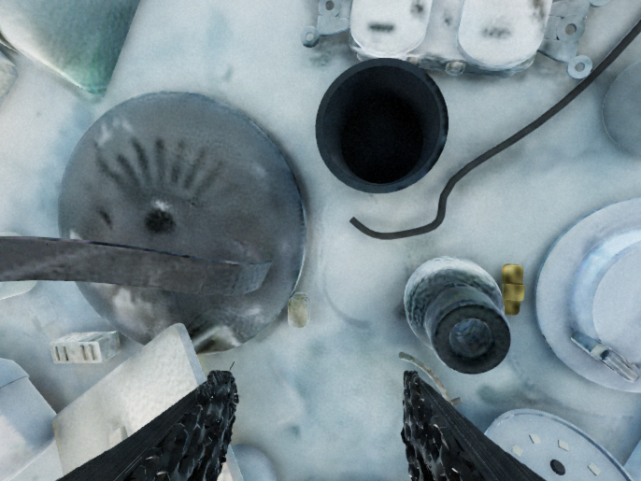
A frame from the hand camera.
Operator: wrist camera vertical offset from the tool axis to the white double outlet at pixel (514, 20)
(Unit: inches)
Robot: up 4.2 inches
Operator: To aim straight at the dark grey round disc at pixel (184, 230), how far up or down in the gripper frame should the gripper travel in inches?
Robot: up 1.2 inches
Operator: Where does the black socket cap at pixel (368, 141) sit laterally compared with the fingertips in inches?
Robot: right 0.7 inches
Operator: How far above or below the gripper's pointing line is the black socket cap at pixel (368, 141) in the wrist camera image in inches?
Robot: up 2.7 inches
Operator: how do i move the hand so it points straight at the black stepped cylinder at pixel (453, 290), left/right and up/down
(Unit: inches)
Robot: right 1.8 inches, then up 0.8 inches
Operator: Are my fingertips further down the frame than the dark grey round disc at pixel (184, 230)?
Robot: yes
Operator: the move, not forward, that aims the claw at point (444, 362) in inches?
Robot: right 1.6 inches, then up 0.1 inches
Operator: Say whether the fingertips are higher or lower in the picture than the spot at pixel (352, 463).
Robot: higher
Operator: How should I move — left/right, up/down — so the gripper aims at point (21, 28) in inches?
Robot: left 4.4 inches, then up 4.3 inches
